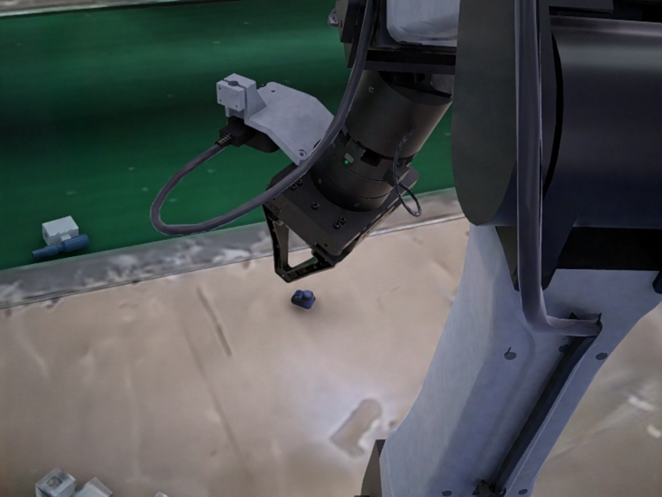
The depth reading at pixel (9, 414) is sixty-three centimetres.
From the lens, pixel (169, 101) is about ninety-five centimetres away.
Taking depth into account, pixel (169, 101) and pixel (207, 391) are thirty-eight centimetres apart.
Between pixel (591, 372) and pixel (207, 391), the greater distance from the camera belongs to pixel (207, 391).
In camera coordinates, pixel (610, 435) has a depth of sixty-nine centimetres.
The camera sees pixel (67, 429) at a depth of sixty-three centimetres.
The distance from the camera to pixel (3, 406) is sixty-four centimetres.
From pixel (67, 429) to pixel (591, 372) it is forty-one centimetres.
